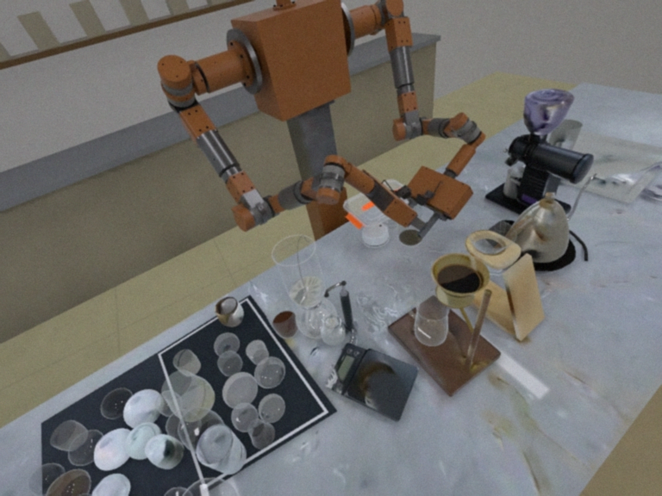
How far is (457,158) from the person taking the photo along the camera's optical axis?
871mm

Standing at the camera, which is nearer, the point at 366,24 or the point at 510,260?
the point at 510,260

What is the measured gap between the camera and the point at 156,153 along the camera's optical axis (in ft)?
7.160

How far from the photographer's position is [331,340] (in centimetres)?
83.9

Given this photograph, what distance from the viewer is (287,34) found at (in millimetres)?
877

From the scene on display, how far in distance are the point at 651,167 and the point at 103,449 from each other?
1.820m

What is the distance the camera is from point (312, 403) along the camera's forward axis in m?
0.752

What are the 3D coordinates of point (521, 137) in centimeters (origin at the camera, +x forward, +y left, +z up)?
(99.7, -58.4, 33.9)

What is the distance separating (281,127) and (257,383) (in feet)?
7.175

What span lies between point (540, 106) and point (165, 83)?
38.48 inches

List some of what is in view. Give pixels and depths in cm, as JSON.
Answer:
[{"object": "cream dripper", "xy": [449, 300], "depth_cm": 71.2}, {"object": "brown dripper stand board", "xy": [450, 362], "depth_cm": 75.3}, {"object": "black coffee grinder", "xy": [561, 164], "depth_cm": 92.4}, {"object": "clear box", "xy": [387, 228], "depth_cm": 103.4}, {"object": "black digital scale", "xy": [364, 385], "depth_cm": 74.1}]

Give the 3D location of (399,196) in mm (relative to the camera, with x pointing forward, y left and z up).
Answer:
(802, -169, 126)

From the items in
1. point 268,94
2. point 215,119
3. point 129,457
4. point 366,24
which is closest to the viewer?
point 129,457

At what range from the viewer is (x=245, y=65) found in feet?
2.922

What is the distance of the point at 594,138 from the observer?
133.7 centimetres

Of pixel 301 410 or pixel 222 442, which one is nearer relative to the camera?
pixel 222 442

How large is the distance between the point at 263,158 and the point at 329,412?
2.243 meters

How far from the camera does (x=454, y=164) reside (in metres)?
0.871
